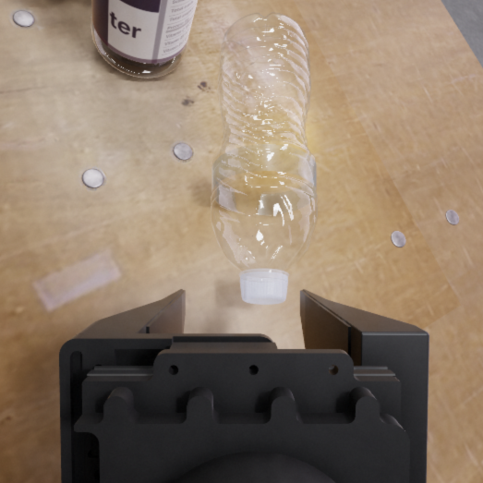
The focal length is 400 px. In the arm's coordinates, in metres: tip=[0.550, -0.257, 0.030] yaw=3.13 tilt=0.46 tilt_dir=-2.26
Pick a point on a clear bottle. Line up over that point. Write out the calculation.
Clear bottle: pixel (269, 148)
Where the gripper would land: (211, 316)
Error right in the picture ≈ 0.016 m
Error up in the picture ≈ 0.087 m
Picture right, in the arm's axes = (cos(yaw), sin(yaw)) = (cos(3.13), sin(3.13)) = (-1.000, 0.012)
Picture up, in the arm's axes = (-sin(yaw), cos(yaw)) = (-0.012, -1.000)
Move = error right × picture right + error up × picture up = 0.016 × (-1.000, 0.012) + 0.087 × (-0.012, -1.000) = (-0.017, -0.087) m
Target = tip + move = (0.550, -0.257) + (-0.017, -0.087) = (0.533, -0.344) m
Distance to move = √((-0.017)² + (-0.087)²) = 0.089 m
Lined up before moving (within 0.02 m)? 0.089 ≥ 0.02, so no
